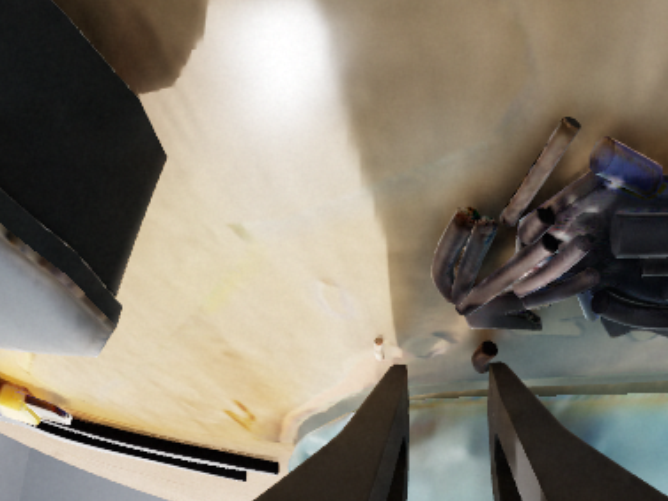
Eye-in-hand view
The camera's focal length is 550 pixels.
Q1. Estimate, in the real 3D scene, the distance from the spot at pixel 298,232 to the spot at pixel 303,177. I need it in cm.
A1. 1.3 cm.

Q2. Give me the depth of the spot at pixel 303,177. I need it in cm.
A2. 6.9 cm.

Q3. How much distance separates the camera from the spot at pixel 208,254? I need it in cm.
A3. 8.8 cm.

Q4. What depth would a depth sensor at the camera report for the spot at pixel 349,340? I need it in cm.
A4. 11.1 cm.

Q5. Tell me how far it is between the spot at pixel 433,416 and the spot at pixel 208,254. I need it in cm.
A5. 6.9 cm.

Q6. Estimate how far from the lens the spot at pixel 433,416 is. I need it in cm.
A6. 12.5 cm.

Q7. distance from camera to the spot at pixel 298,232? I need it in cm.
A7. 8.0 cm.

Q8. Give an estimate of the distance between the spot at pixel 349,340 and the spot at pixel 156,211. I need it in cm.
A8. 4.9 cm.

